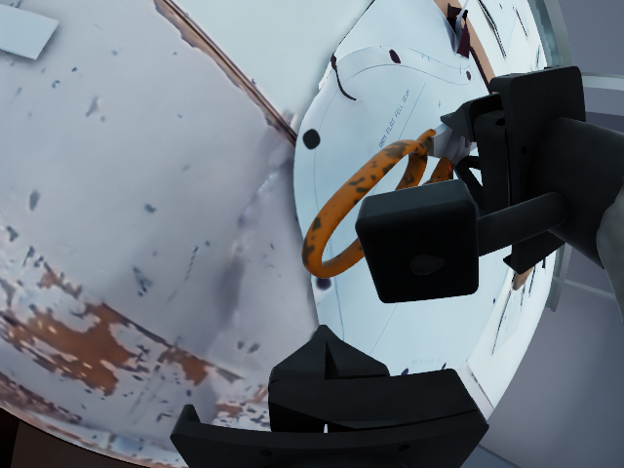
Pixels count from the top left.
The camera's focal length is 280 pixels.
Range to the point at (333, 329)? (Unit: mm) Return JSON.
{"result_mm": 236}
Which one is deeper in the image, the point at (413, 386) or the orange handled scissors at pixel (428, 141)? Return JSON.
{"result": "orange handled scissors at pixel (428, 141)"}
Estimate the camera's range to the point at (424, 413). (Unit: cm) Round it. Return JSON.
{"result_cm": 7}
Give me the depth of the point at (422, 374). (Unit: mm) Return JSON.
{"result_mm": 84}
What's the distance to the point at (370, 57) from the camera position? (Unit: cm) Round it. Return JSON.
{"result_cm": 20}
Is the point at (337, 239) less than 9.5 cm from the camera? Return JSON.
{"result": false}
